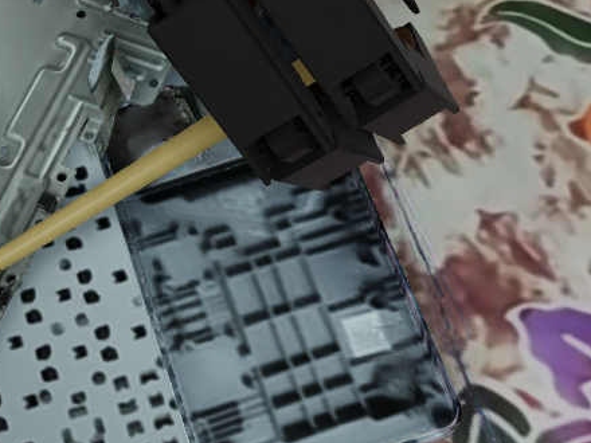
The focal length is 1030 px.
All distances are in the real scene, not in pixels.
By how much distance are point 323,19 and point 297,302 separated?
12.0 cm

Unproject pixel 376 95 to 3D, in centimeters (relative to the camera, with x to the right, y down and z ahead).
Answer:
(2.0, -3.1, 25.8)

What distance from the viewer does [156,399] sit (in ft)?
1.05

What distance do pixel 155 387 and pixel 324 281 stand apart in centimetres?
6.5

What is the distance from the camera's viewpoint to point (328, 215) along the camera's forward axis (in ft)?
1.14

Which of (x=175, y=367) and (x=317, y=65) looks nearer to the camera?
(x=317, y=65)

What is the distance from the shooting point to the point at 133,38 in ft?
1.20

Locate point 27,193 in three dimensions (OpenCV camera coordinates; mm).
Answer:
(-91, -9, 344)

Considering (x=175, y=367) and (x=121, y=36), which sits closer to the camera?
(x=175, y=367)

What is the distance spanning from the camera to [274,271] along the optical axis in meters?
0.34

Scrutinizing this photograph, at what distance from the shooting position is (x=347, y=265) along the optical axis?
1.121ft

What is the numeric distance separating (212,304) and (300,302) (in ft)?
0.09

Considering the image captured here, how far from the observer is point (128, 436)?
0.31 m

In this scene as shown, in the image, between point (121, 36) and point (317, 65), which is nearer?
point (317, 65)

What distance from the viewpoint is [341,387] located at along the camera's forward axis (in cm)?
32.5

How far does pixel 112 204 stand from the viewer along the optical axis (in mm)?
338

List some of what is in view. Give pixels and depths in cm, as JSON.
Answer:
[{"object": "tan brush", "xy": [94, 198], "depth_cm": 33.4}, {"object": "grey keyboard assembly", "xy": [151, 387], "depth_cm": 32.0}]
